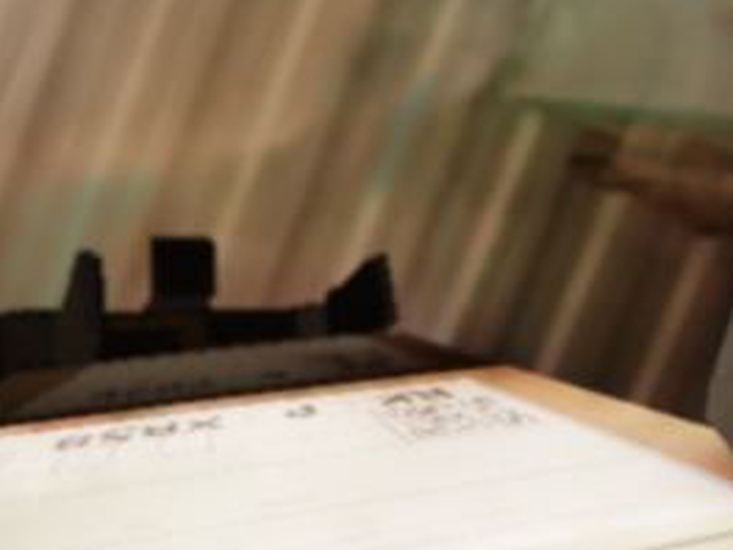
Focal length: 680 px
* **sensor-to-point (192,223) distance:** 142 millimeters.
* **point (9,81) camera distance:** 134 millimeters.
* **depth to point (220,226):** 143 millimeters.
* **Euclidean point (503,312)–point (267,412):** 63 millimeters.
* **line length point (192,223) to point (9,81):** 42 millimeters.
